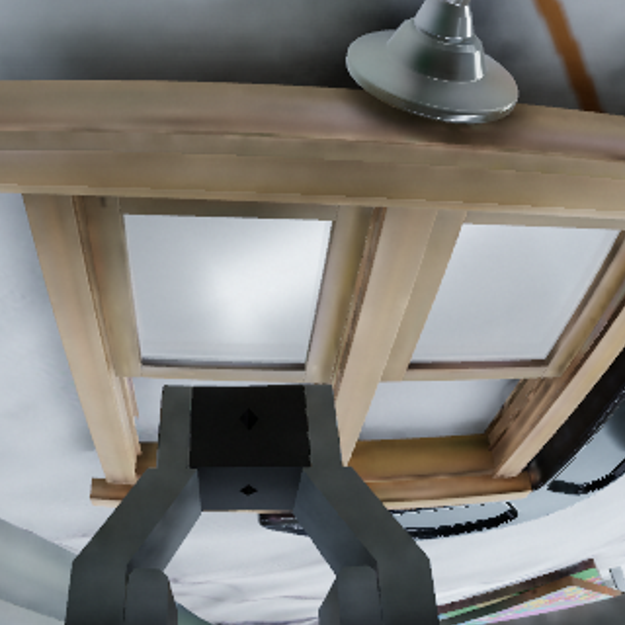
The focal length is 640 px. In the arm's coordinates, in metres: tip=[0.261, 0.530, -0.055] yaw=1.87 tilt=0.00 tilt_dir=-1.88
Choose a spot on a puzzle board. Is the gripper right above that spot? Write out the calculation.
Puzzle board: at (473, 602)
Where the gripper would land: (244, 290)
Gap right in the image ≈ 0.154 m
Gap up in the image ≈ -0.311 m
Image right, in the arm's axes = (cos(yaw), sin(yaw)) = (cos(1.87), sin(1.87)) = (-0.295, 0.956)
Image up, in the arm's axes = (-sin(yaw), cos(yaw)) = (-0.956, -0.295)
Move = gap right × image right + gap up × image up = 0.154 × (-0.295, 0.956) + (-0.311) × (-0.956, -0.295) = (0.252, 0.239) m
Target = tip + move = (0.261, 0.530) + (0.252, 0.239) = (0.513, 0.769) m
Length of the move = √(0.252² + 0.239²) = 0.347 m
Lined up (within 0.02 m)? 0.347 ≥ 0.02, so no
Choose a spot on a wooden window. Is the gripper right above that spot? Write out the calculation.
Wooden window: at (375, 202)
Where the gripper would land: (244, 290)
Gap right in the image ≈ 0.021 m
Gap up in the image ≈ 0.032 m
Image right, in the arm's axes = (cos(yaw), sin(yaw)) = (cos(1.87), sin(1.87)) = (-0.295, 0.956)
Image up, in the arm's axes = (-sin(yaw), cos(yaw)) = (-0.956, -0.295)
Move = gap right × image right + gap up × image up = 0.021 × (-0.295, 0.956) + 0.032 × (-0.956, -0.295) = (-0.037, 0.011) m
Target = tip + move = (0.261, 0.530) + (-0.037, 0.011) = (0.224, 0.541) m
Length of the move = √((-0.037)² + 0.011²) = 0.039 m
Lined up (within 0.02 m)? 0.039 ≥ 0.02, so no
